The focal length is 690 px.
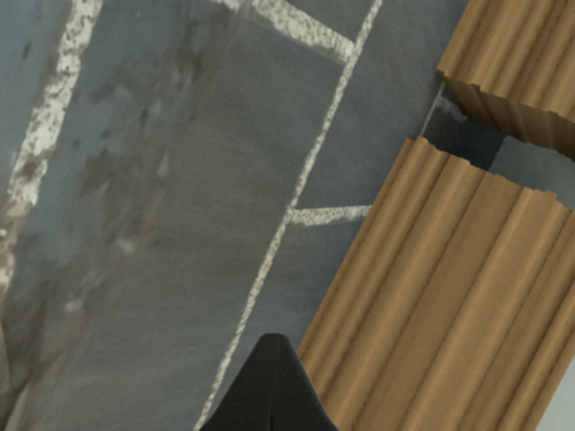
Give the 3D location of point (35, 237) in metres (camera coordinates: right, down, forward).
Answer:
(-0.246, 0.021, 0.673)

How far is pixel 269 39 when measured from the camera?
89.0 cm

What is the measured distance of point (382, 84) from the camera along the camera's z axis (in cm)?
133.2

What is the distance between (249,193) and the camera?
104.1 cm

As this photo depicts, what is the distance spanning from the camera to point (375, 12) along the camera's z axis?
1.15 m

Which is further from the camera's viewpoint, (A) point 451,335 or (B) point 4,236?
(A) point 451,335

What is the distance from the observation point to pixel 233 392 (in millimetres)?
95

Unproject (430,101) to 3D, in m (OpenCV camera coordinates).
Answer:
(0.350, -0.277, 1.686)

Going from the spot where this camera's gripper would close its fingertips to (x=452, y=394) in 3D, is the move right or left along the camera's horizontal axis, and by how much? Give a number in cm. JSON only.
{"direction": "right", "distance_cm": 36.5}

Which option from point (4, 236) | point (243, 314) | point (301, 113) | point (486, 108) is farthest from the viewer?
point (486, 108)

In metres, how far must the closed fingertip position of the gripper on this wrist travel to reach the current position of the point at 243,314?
1.13

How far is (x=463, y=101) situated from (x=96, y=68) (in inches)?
52.75

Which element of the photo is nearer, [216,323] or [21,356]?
[21,356]

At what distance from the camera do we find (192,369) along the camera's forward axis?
115.6cm

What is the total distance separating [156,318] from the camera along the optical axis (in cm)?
96.4

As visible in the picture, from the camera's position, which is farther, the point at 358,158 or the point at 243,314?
the point at 358,158

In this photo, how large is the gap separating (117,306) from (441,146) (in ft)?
4.45

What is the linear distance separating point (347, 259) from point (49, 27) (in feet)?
3.79

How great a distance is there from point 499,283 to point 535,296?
0.255 feet

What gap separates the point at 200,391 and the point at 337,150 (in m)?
0.50

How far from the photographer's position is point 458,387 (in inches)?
59.75

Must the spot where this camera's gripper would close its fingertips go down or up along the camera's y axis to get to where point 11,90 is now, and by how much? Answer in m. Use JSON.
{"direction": "up", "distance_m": 0.129}

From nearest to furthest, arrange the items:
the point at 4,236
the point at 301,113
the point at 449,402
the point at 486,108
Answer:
the point at 4,236 < the point at 301,113 < the point at 449,402 < the point at 486,108

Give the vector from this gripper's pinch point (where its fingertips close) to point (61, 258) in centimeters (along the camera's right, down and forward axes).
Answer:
(-23.4, 1.9, 59.8)

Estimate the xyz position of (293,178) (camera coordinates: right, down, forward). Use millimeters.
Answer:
(10, -63, 1161)

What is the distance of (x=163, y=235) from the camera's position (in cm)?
88.1

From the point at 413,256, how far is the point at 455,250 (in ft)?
0.31
